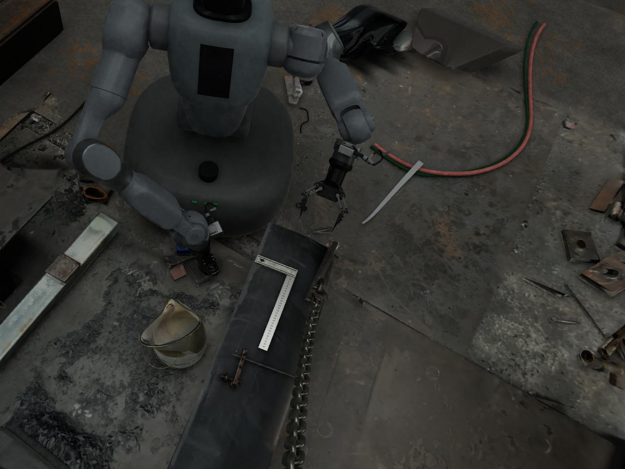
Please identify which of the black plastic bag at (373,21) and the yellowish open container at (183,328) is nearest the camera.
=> The yellowish open container
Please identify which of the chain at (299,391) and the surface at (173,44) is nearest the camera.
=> The chain at (299,391)
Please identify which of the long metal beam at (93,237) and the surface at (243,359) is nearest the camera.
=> The surface at (243,359)
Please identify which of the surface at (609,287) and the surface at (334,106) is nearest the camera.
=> The surface at (334,106)
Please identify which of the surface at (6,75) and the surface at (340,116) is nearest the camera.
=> The surface at (340,116)
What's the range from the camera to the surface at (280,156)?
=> 1.98 meters
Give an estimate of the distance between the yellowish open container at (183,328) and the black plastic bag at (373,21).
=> 1.50 meters
